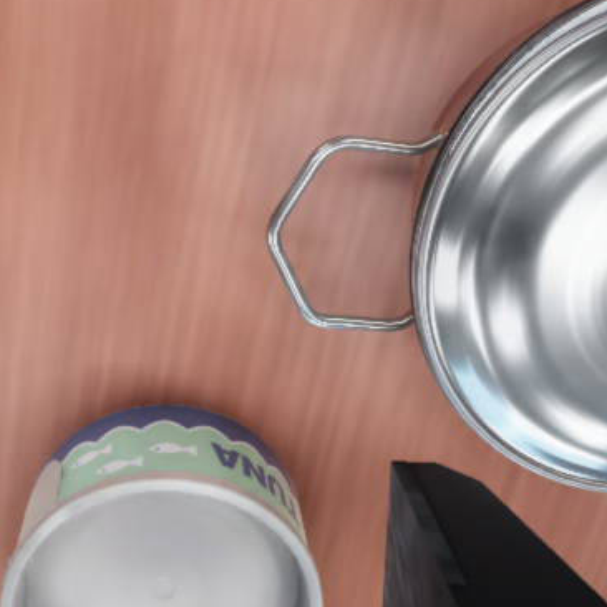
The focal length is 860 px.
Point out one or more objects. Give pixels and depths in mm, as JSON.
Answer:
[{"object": "short tuna can", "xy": [141, 602], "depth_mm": 190}, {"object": "silver pot", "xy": [511, 58], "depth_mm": 139}]

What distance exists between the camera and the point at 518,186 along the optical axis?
0.142 m

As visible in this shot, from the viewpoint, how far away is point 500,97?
5.47 inches

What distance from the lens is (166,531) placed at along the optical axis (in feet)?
0.601

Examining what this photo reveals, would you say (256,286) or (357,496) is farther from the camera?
(357,496)

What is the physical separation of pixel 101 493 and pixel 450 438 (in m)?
0.084

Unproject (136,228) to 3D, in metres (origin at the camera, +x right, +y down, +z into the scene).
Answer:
(-0.035, -0.016, 0.178)

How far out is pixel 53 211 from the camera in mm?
174

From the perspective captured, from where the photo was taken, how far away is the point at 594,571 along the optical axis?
9.11 inches

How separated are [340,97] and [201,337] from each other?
0.061 m

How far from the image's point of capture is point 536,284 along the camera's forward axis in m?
0.147

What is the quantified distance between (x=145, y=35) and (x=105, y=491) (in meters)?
0.089

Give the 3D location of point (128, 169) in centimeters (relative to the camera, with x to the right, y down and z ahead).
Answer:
(-3.6, -2.8, 17.2)

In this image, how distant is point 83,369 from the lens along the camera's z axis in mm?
189

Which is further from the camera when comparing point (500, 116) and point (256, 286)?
point (256, 286)

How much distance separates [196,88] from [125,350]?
0.198 feet

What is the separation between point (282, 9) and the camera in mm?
164
